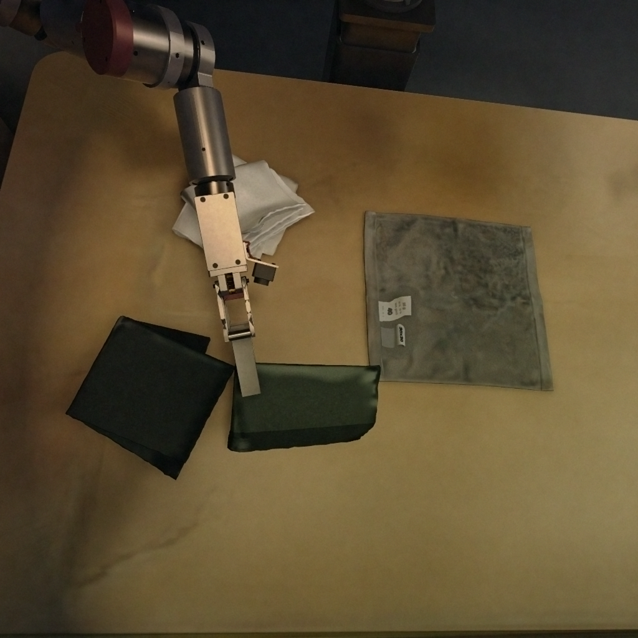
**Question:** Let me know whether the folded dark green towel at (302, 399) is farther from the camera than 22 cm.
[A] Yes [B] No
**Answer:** [A]

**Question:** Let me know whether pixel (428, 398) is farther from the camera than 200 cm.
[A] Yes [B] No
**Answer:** [B]

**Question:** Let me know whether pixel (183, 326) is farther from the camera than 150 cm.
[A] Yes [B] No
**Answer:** [B]

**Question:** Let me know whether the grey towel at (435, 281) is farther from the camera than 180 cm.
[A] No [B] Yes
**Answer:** [A]

